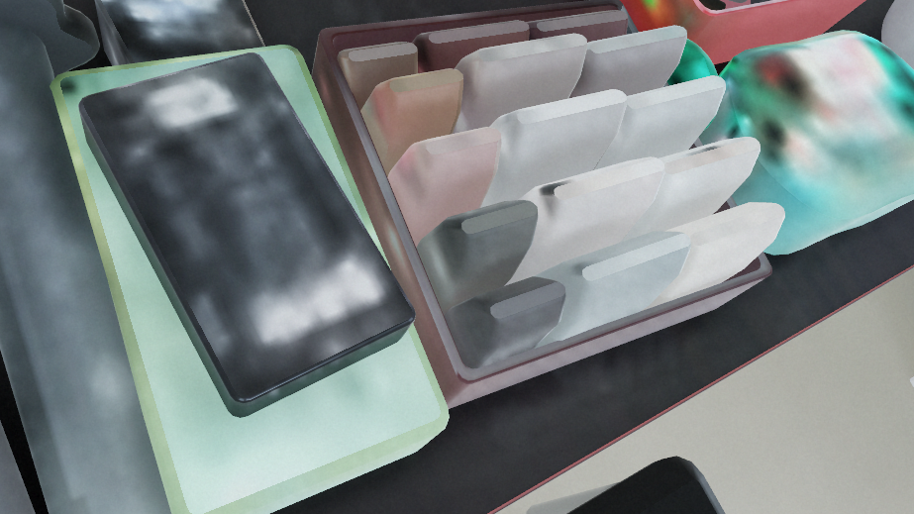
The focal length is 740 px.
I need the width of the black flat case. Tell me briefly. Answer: Approximately 5.9 cm.
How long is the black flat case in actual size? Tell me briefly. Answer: Maybe 10.6 cm.
